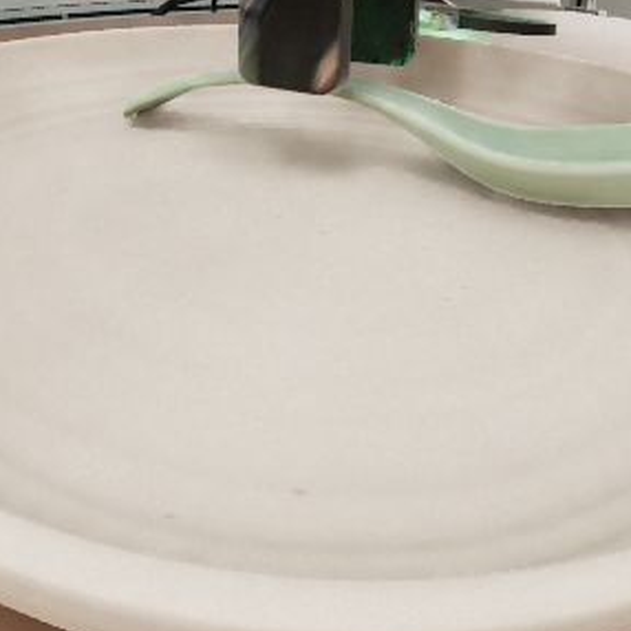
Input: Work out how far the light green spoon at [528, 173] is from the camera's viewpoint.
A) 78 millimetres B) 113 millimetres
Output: B)
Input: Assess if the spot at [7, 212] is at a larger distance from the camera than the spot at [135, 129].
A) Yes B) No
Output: B)
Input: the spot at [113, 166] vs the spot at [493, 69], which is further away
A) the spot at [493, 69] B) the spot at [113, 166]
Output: A)
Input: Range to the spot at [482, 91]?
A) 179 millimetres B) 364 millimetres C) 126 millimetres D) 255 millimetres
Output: A)
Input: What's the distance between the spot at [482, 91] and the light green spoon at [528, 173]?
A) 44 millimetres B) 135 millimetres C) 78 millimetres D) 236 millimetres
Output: C)
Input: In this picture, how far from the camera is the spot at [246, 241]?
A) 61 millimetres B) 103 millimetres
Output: B)
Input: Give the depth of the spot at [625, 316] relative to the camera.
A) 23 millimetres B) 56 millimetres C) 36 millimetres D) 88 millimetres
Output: D)
